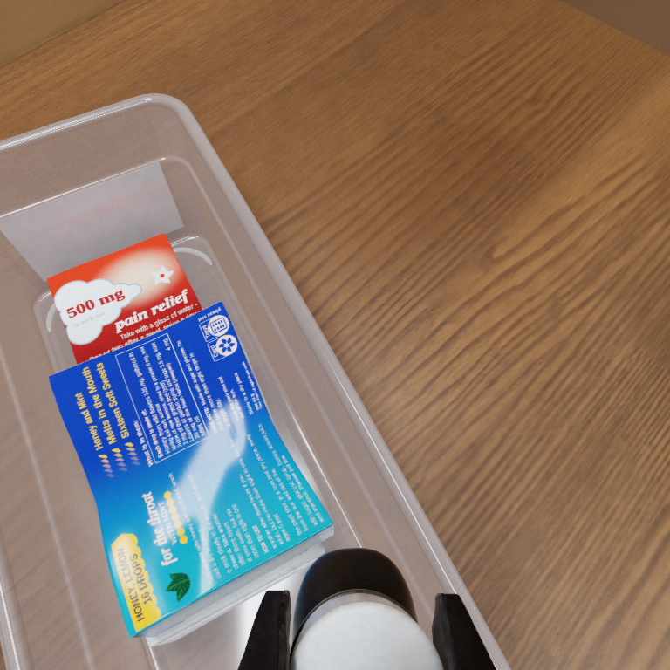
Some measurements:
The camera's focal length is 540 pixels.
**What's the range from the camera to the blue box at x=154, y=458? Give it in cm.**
Around 21 centimetres

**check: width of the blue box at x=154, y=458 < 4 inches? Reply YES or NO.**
YES

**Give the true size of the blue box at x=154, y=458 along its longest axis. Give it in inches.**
Around 4 inches

